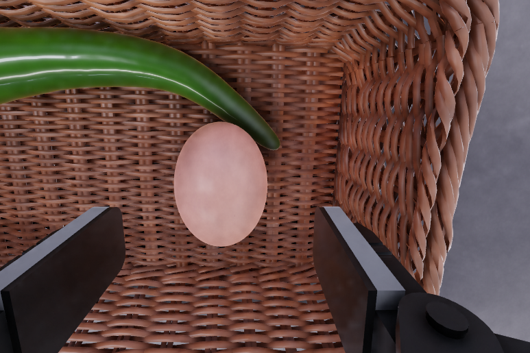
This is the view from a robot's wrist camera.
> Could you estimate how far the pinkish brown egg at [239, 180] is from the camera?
101 millimetres
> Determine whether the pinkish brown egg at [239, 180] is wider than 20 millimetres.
Yep
